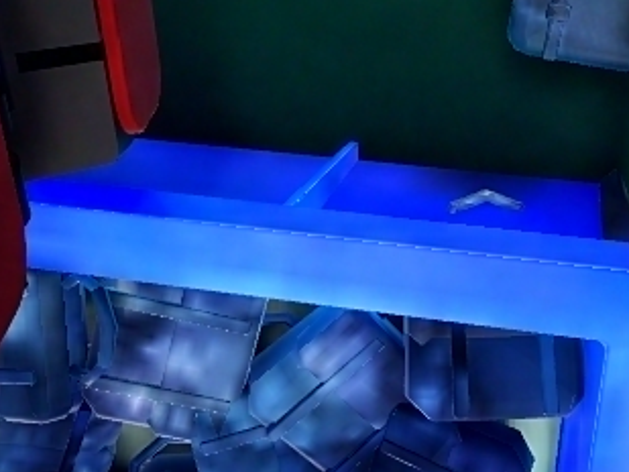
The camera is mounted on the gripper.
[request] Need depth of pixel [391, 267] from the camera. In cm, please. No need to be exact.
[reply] 15 cm
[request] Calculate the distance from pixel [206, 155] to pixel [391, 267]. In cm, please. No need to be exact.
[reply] 9 cm
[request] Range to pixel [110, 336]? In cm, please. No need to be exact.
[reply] 18 cm
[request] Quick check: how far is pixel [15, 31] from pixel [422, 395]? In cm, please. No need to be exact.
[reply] 11 cm
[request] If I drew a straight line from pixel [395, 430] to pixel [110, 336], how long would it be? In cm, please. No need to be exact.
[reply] 7 cm
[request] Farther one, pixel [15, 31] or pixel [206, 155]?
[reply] Pixel [206, 155]
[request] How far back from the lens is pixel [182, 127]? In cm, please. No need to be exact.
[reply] 24 cm
